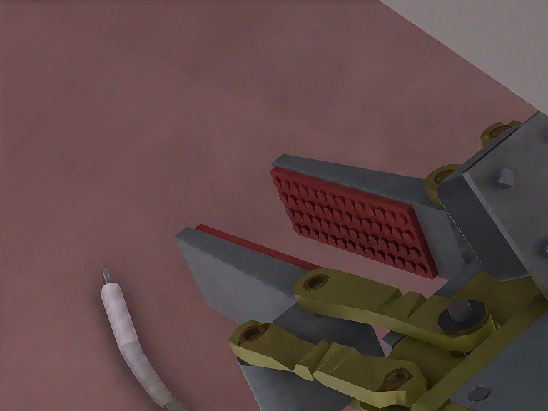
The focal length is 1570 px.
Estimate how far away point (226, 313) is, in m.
0.41
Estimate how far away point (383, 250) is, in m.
0.40
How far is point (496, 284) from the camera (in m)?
0.34
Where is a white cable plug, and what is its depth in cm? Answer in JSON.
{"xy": [134, 352], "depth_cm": 46.1}
